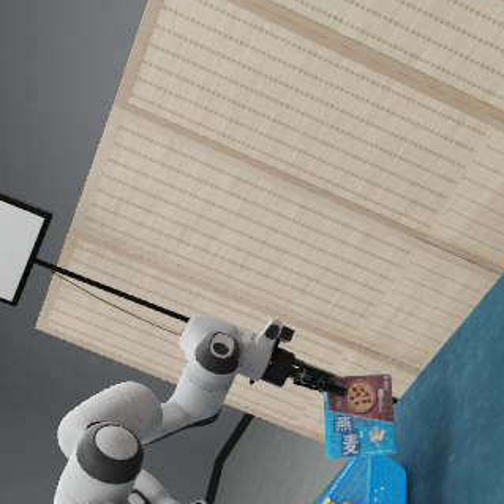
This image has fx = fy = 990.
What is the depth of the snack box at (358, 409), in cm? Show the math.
Actual span: about 16.2 cm
Opposite edges: (356, 376), (361, 456)
Span in the image = sqrt((361 - 356)^2 + (456 - 376)^2) = 80 px
Distance from the camera = focal length * actual span / span in the image = 990 * 16.2 / 80 = 200.5 cm
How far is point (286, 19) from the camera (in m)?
2.289
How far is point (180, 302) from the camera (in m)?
3.112
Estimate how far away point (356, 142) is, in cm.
256.2
